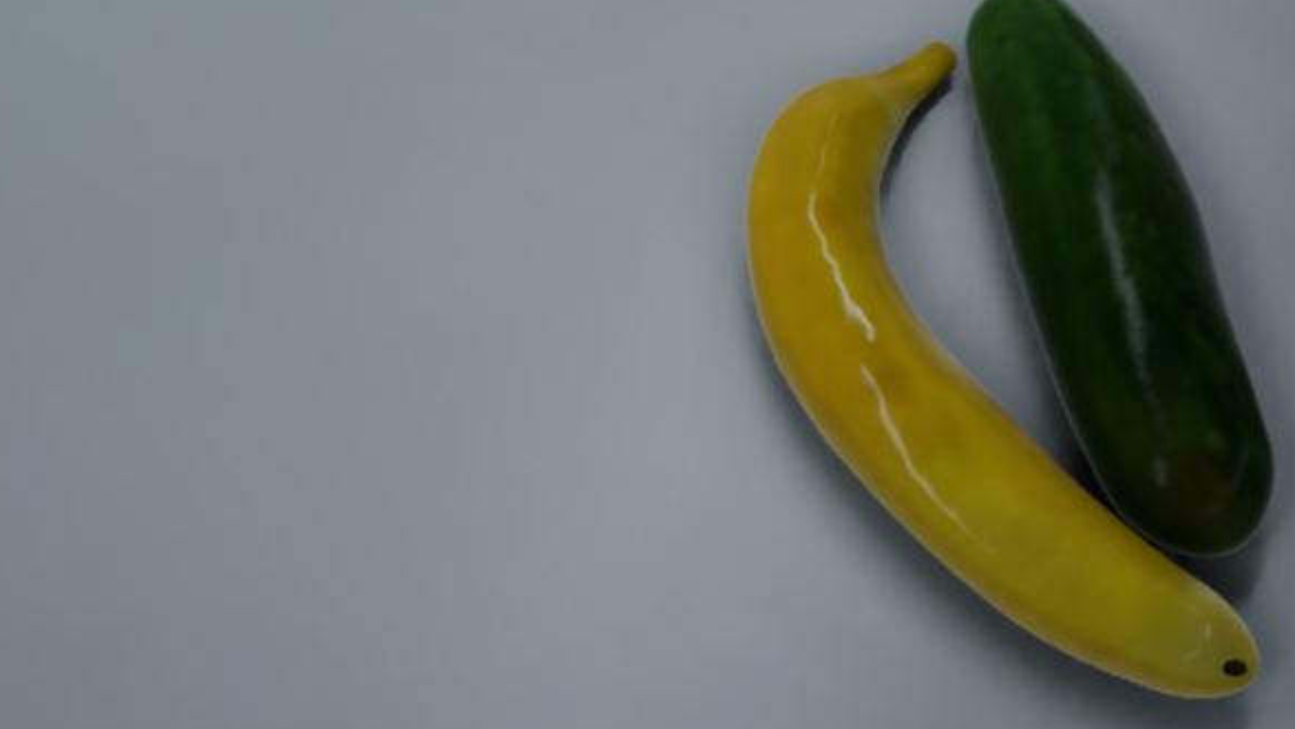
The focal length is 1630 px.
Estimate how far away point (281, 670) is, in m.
0.405
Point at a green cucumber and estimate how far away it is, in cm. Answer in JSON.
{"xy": [1201, 484], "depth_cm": 36.8}
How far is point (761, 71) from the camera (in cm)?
48.5
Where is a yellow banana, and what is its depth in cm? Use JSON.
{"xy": [931, 473], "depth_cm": 37.8}
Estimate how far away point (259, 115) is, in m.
0.500
